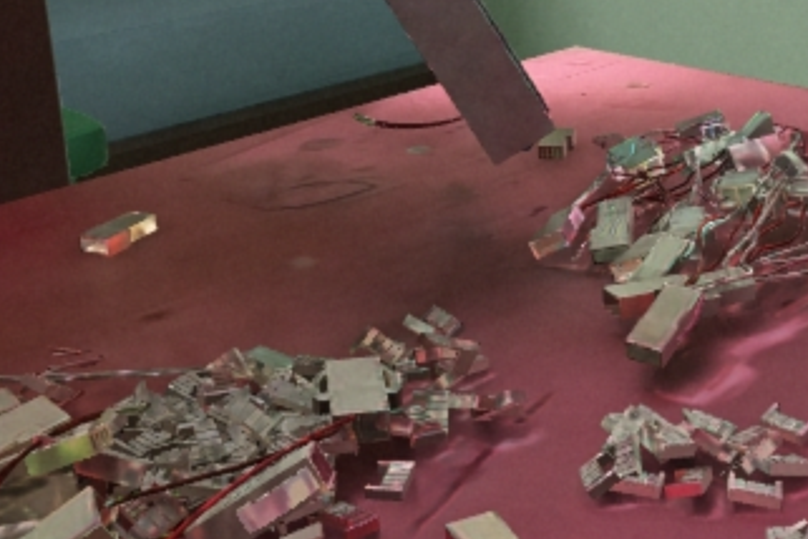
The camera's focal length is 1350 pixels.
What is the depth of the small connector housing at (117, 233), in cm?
45.6
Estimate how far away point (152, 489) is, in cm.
27.1
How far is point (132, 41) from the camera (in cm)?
202.4
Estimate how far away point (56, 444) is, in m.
0.280
